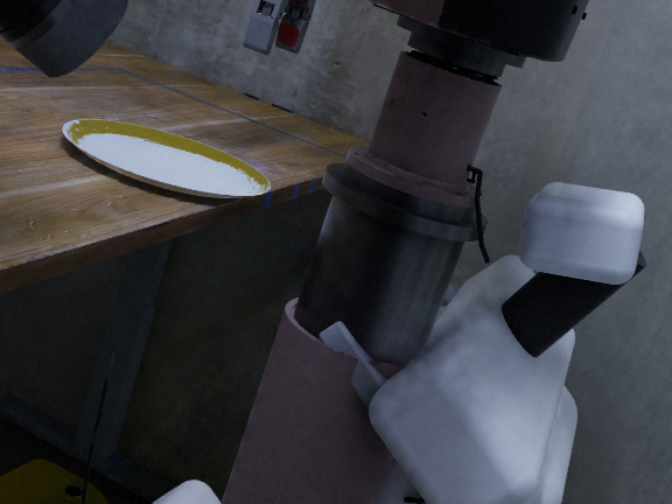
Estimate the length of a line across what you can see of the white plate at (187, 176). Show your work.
True span ≈ 25.9 cm
Edges: (61, 130), (269, 189)
Span in pixels = sqrt((269 - 61)^2 + (189 - 130)^2) = 216 px
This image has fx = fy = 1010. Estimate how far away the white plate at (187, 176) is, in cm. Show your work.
Distance = focal length * true span / span in pixels = 1010 * 25.9 / 216 = 121.1 cm
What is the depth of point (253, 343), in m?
2.065
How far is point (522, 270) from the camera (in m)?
1.299
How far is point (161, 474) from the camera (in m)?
2.189
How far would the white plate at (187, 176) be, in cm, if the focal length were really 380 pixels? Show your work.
Distance = focal length * true span / span in pixels = 380 * 25.9 / 216 = 45.6 cm
